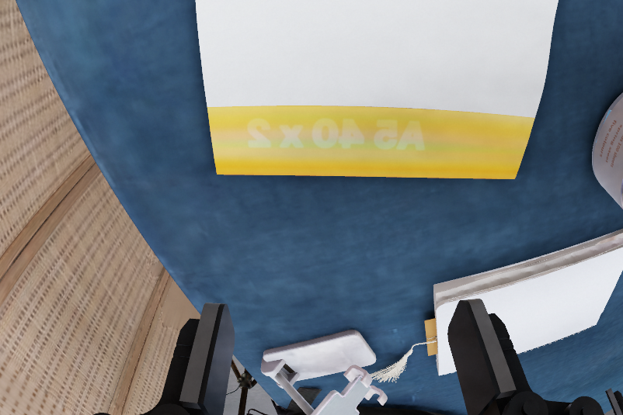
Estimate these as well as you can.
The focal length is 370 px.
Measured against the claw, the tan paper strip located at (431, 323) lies right.
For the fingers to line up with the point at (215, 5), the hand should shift 6 centimeters to the left.
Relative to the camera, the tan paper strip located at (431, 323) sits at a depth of 32 centimeters.
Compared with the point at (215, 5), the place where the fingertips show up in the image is lower.
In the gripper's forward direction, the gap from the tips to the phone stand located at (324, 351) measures 13 centimeters.
